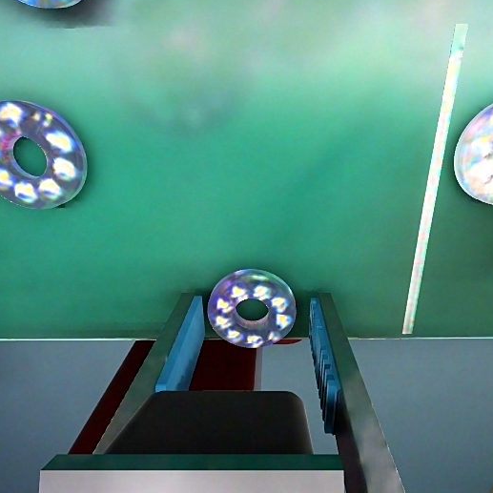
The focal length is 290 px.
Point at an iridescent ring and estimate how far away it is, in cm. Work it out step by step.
Position in the image: (233, 326)
Endpoints: (207, 308), (295, 308)
Size in the image = 295 − 207 = 88 px
Actual size ≈ 4.0 cm
Distance = focal length × actual size / size in the image = 290 × 4.0 / 88 = 13.2 cm
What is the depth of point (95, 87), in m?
0.108
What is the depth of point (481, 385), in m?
1.211
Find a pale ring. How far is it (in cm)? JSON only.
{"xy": [472, 157], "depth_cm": 11.0}
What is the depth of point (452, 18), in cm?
10.0
